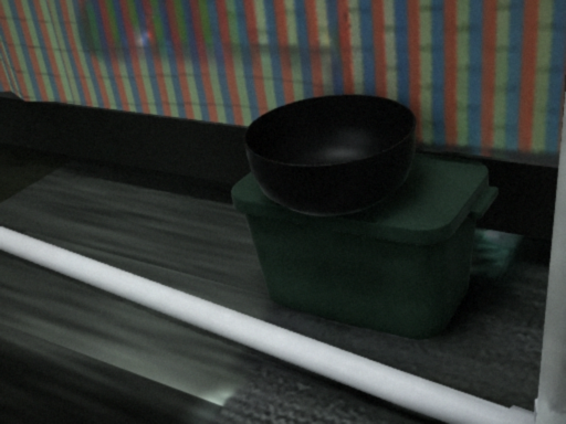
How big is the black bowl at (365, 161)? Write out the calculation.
True size ~ 16.7 cm
Edges: (250, 163), (415, 147)
Size in the image = sqrt((415 - 250)**2 + (163 - 147)**2) = 166 px
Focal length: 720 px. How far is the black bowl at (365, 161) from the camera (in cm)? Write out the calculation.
Distance = focal length * true size / size in the image = 720 * 16.7 / 166 = 72.4 cm
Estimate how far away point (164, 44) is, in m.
0.966
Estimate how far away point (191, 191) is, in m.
1.178
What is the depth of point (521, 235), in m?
0.943
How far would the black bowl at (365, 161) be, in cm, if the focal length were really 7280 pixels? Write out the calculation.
Distance = focal length * true size / size in the image = 7280 * 16.7 / 166 = 732.4 cm
